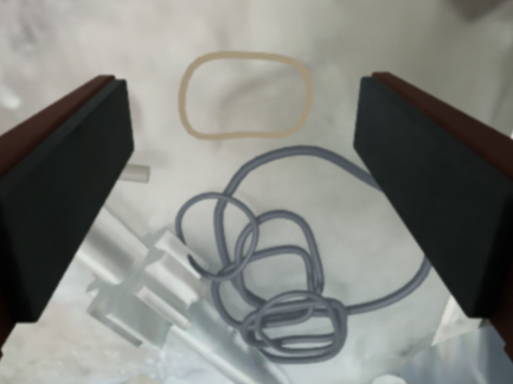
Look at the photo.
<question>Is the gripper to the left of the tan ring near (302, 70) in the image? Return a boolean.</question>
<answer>true</answer>
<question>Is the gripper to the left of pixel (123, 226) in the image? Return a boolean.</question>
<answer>false</answer>
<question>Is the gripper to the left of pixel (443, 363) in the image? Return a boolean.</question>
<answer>true</answer>
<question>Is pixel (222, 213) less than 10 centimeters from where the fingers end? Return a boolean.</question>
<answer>true</answer>
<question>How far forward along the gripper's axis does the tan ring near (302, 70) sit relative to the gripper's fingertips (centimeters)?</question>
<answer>Roughly 2.3 centimeters ahead of the tips.</answer>
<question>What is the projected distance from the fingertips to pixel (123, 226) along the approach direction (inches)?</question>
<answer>Looks like 0.6 inches.</answer>
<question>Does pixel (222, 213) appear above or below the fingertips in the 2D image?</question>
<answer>Pixel (222, 213) appears below the fingertips in the 2D image.</answer>
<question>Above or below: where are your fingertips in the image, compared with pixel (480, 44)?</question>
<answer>The fingertips appear below pixel (480, 44) in the image.</answer>
